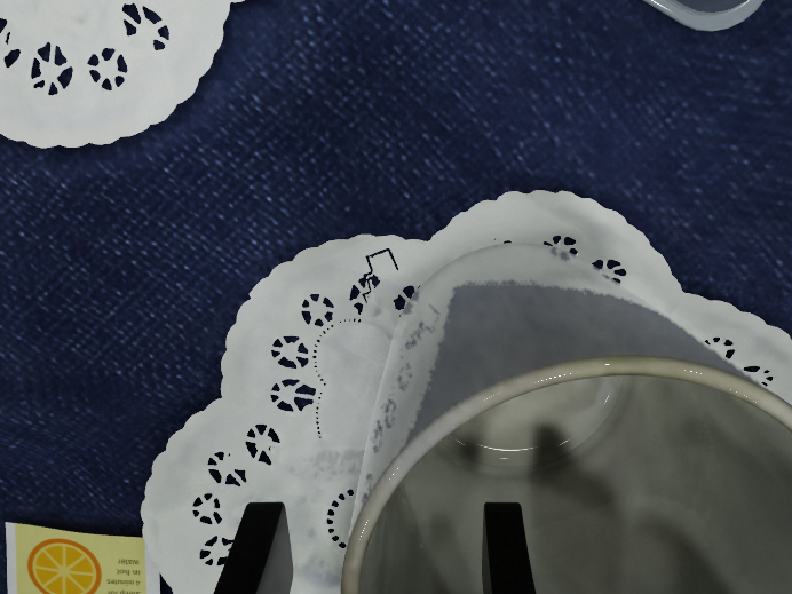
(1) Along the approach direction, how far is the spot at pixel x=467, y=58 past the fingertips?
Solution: 11.6 centimeters from the fingertips.
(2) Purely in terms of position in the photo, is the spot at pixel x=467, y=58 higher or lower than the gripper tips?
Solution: In the photo, the spot at pixel x=467, y=58 appears higher than the gripper tips.
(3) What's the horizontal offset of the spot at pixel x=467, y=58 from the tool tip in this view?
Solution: Roughly 1.9 centimeters right for the spot at pixel x=467, y=58.
